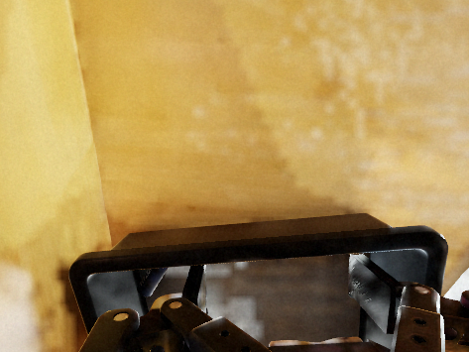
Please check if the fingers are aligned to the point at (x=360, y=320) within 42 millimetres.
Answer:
no
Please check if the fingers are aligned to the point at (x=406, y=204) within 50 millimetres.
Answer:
no
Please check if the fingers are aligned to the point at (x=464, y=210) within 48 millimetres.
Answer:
no
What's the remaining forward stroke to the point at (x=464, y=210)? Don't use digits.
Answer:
eleven millimetres
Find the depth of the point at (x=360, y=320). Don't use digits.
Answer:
two hundred one millimetres
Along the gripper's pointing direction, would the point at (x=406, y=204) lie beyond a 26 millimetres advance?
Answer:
no
